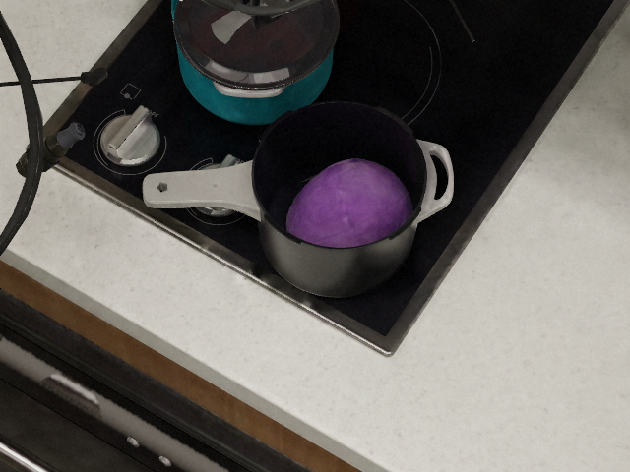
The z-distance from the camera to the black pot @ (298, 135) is 1.3 m.
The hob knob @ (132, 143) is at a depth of 1.3 m.
